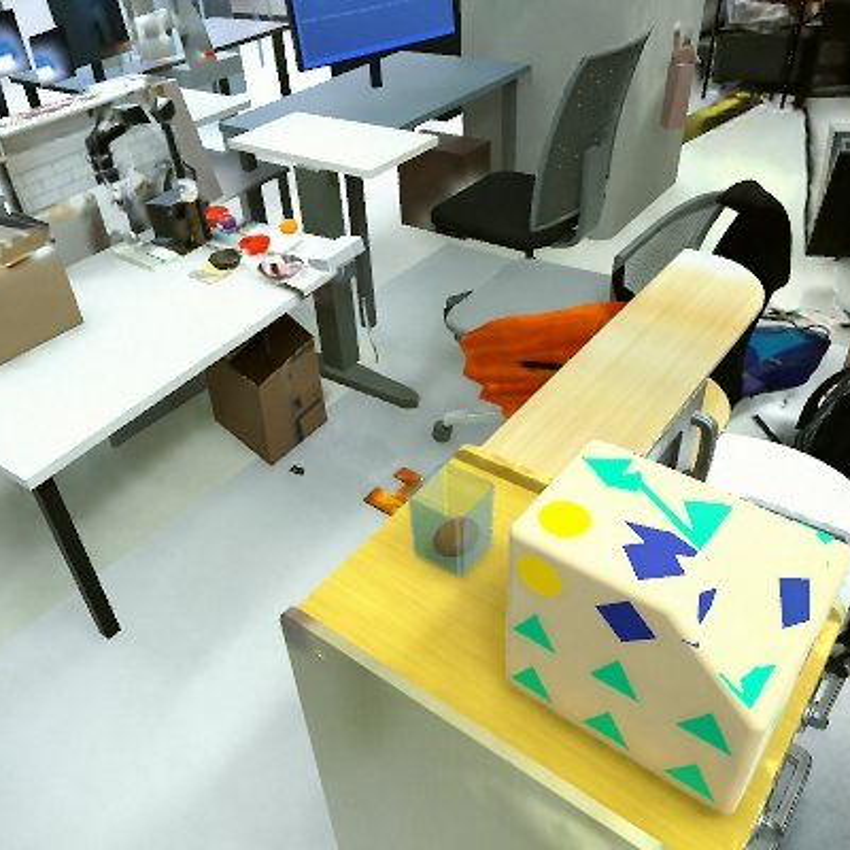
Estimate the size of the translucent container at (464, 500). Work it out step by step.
Actual size ≈ 9.9 cm
Opposite edges: (447, 573), (453, 465)
Size in the image = √((453 - 447)² + (573 - 465)²) = 108 px
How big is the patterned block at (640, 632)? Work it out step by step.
Actual size ≈ 19.9 cm
Opposite edges: (592, 735), (710, 486)
Size in the image = √((710 - 592)² + (735 - 486)²) = 276 px
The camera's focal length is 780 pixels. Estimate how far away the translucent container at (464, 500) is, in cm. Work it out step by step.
Distance from the camera = focal length · actual size / size in the image = 780 · 9.9 / 108 = 71.5 cm
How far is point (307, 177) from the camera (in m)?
2.37
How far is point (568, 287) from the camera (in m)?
2.22
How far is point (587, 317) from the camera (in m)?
1.63
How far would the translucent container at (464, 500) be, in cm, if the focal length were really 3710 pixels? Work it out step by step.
Distance from the camera = focal length · actual size / size in the image = 3710 · 9.9 / 108 = 340.1 cm
